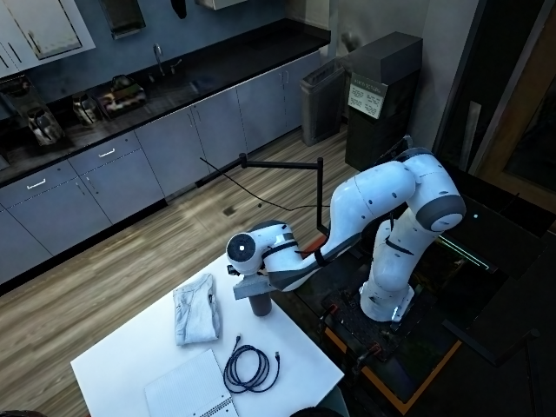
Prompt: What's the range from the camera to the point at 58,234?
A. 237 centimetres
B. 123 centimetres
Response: A.

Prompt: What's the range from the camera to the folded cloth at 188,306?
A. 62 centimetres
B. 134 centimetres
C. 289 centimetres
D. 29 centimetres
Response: B.

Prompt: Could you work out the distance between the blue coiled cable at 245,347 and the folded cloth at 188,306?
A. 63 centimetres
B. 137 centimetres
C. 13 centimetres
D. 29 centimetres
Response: D.

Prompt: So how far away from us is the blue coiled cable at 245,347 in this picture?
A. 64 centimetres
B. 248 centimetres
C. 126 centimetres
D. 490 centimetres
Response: C.

